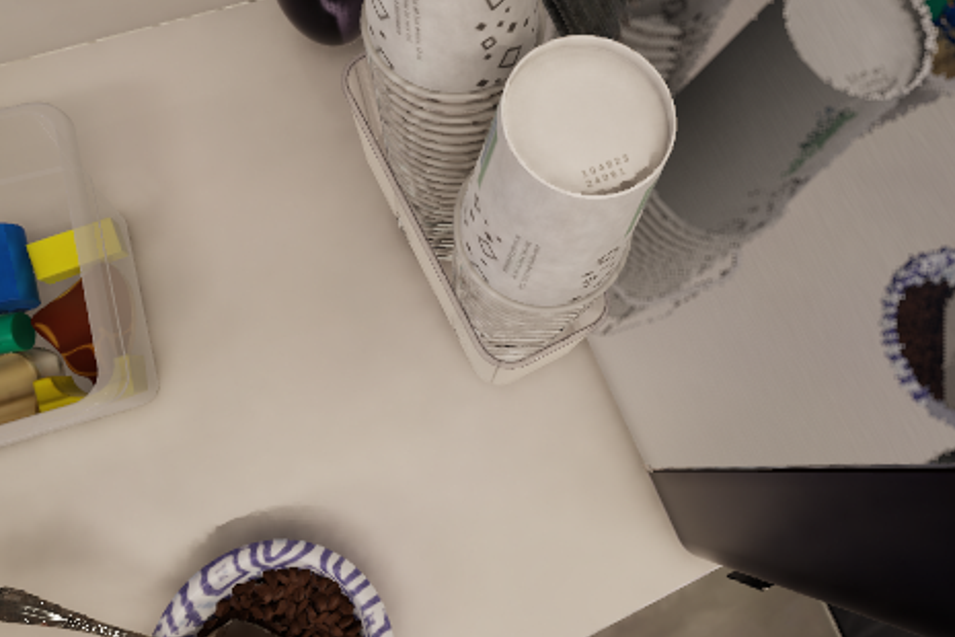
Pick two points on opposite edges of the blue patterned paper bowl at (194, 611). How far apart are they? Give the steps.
Actual size ≈ 12.8 cm
Edges: (187, 583), (387, 615)
Apparent size = √((387 - 187)² + (615 - 583)²) = 203 px
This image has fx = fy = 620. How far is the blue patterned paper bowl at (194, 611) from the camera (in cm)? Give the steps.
Distance = focal length · actual size / apparent size = 620 · 12.8 / 203 = 39.1 cm
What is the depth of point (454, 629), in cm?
43.7
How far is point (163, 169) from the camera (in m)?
0.503
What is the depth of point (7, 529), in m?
0.423
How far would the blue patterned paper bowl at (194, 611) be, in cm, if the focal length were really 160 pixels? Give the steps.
Distance = focal length · actual size / apparent size = 160 · 12.8 / 203 = 10.1 cm
